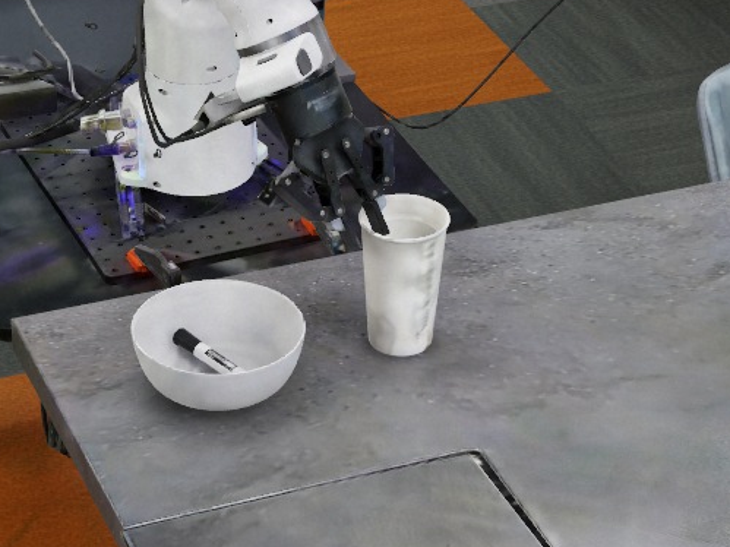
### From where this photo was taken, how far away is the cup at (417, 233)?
2.56 m

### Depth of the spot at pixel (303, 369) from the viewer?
2.55 m

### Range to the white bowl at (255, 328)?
2.56 m

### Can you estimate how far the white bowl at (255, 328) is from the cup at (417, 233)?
0.19 m

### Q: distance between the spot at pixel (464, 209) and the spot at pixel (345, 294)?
0.42 m

